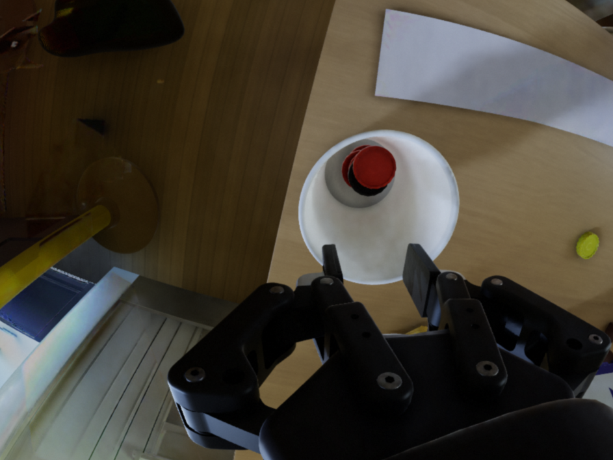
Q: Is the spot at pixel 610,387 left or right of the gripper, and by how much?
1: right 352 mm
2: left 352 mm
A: 1
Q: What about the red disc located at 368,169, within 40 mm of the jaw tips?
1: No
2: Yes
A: 1
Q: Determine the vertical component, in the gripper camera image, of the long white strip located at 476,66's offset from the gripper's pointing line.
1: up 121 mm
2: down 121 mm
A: 1
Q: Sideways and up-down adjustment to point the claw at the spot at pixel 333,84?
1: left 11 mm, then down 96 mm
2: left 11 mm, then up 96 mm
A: 2
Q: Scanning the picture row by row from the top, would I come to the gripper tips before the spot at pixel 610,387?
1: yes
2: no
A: 1
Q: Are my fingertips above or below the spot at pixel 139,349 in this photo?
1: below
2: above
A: 2
